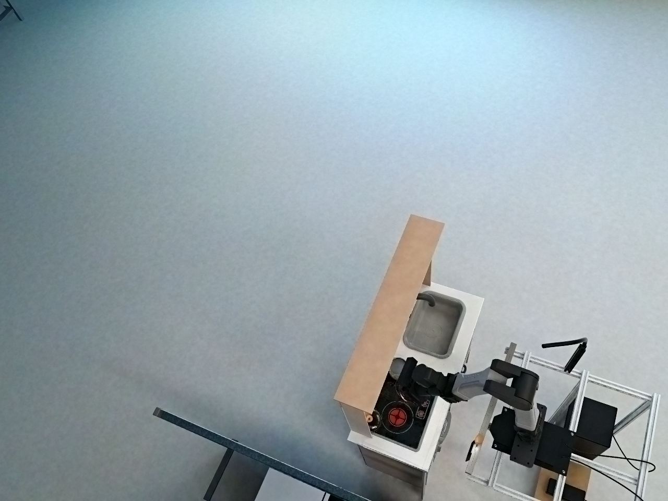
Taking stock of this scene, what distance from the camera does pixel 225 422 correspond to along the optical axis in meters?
2.728

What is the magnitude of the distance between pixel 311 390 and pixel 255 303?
0.560 metres

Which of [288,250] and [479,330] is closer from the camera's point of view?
[479,330]

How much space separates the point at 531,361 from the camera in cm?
197.1

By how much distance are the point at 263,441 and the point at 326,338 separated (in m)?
0.569

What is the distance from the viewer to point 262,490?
1748 millimetres

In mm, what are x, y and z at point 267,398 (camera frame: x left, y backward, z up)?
(317, -2761, -707)

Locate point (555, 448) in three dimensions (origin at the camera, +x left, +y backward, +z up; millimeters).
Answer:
(-678, -1780, -607)

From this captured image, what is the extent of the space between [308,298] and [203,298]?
0.565 metres

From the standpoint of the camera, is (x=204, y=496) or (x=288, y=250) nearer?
(x=204, y=496)

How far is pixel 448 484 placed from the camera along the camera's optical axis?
8.128ft

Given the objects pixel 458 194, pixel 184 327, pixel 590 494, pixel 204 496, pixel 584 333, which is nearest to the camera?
pixel 590 494

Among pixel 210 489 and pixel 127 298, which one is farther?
pixel 127 298

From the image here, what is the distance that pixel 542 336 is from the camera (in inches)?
108.18

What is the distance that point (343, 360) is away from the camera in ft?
9.217

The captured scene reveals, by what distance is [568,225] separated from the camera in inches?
119.25

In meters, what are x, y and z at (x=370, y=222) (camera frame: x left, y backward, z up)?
(-0.202, -3.189, 0.156)

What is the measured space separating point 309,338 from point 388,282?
1223 mm

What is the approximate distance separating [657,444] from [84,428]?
8.517ft

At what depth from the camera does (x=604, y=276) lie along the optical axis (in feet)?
9.384

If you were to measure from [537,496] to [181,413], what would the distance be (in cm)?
162.2

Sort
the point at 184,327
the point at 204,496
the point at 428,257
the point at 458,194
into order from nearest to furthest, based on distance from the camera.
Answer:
1. the point at 428,257
2. the point at 204,496
3. the point at 184,327
4. the point at 458,194

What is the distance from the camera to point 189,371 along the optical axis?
2.879m
